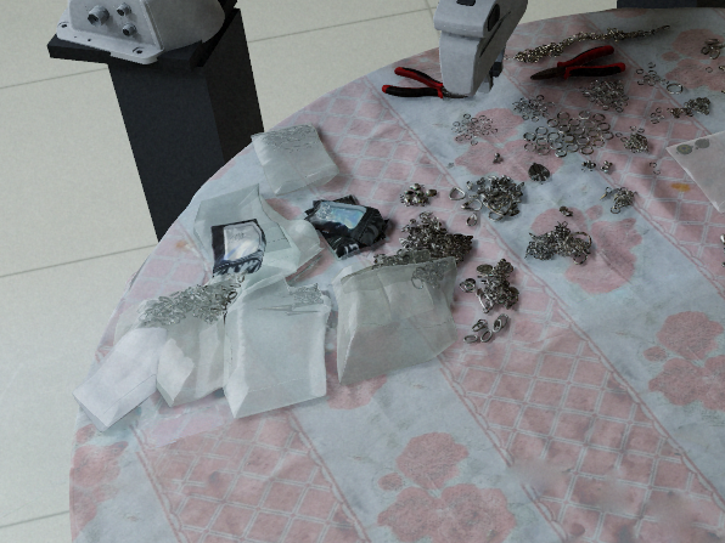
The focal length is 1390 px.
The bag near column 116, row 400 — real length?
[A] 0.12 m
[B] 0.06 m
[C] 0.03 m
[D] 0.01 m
[A] 0.12 m

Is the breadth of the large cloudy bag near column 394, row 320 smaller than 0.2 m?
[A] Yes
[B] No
[A] Yes

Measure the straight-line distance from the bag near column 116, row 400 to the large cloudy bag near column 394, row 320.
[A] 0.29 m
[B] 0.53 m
[A] 0.29 m

